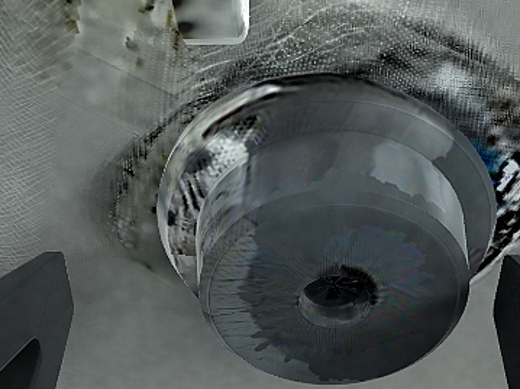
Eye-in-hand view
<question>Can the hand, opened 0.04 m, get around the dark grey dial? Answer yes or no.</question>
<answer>no</answer>
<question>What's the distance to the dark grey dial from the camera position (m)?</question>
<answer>0.103 m</answer>
